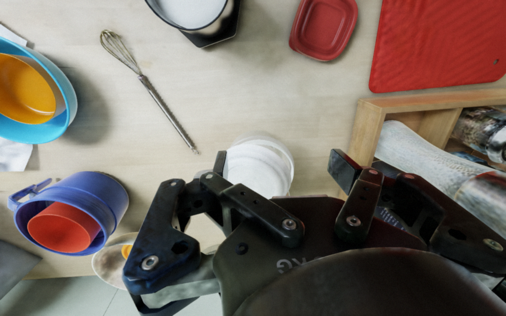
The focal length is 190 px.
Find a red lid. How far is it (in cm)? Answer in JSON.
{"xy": [335, 27], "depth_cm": 22.3}
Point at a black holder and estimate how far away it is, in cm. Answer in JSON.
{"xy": [221, 31], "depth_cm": 20.7}
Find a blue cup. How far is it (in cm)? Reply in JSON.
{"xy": [119, 196], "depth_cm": 29.7}
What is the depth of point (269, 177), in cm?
21.6
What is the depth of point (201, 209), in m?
0.114
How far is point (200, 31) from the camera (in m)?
0.159
